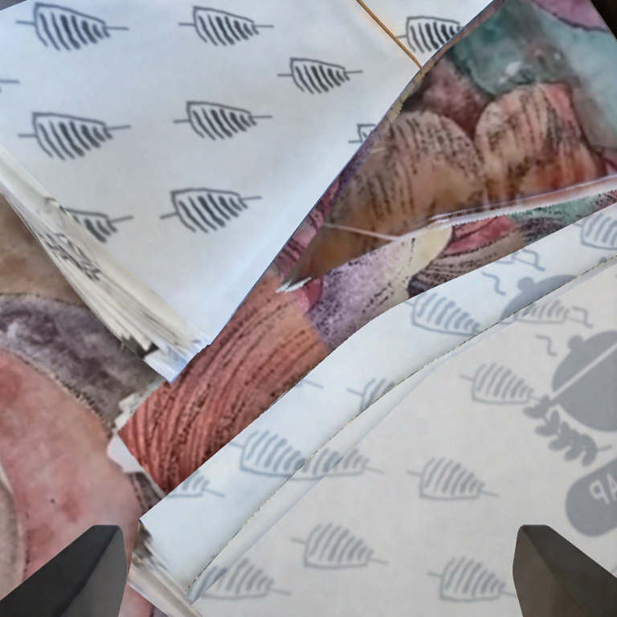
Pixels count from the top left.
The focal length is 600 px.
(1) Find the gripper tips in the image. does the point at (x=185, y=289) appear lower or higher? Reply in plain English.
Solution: The point at (x=185, y=289) is higher in the image.
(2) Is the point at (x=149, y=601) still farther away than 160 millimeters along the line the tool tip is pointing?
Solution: no
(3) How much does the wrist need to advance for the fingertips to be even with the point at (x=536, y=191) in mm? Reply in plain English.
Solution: Something like 171 millimeters.
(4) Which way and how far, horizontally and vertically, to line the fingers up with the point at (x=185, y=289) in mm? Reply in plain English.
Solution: 39 millimeters to the left and 10 millimeters up, then it's aligned.
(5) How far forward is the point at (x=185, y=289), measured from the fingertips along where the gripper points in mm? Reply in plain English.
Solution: Roughly 98 millimeters ahead of the tips.
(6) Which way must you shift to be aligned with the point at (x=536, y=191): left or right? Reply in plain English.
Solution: Hmm, right.
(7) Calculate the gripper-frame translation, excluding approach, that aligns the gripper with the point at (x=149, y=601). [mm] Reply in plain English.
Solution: Jog 55 millimeters to the left and 93 millimeters down.
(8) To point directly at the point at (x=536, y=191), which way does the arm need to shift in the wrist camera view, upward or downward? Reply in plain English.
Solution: The gripper should go up.
